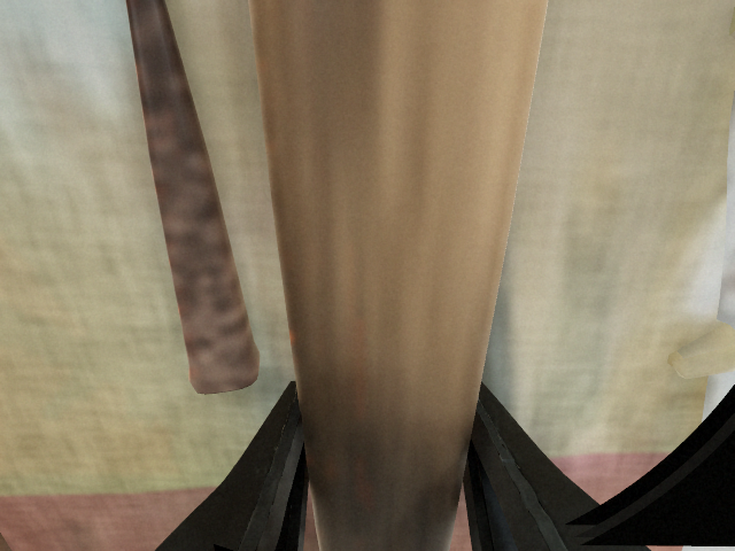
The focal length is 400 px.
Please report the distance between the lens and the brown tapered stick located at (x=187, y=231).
Looks like 8.4 centimetres.
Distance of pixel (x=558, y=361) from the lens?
11.0 centimetres from the camera.
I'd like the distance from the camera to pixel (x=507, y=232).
It's roughly 6.7 centimetres from the lens.
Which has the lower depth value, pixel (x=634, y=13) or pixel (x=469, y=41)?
Pixel (x=469, y=41), by the look of it.
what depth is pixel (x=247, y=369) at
Around 9.8 centimetres.
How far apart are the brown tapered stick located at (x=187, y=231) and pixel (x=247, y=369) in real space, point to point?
It comes to 3.6 centimetres.
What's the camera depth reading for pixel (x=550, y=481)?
The camera is 7.0 centimetres from pixel (x=550, y=481).
